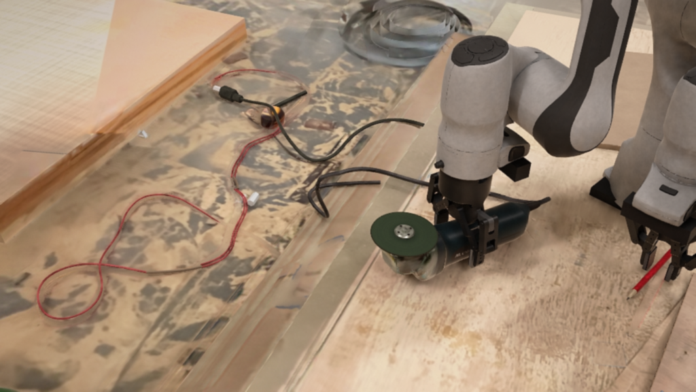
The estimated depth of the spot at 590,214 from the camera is 43.6 inches.
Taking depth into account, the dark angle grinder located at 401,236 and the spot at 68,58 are 53.3 inches apart.
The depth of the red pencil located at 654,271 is 38.8 inches.
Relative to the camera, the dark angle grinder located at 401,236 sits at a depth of 36.5 inches.
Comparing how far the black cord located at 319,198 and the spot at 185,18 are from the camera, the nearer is the black cord located at 319,198.
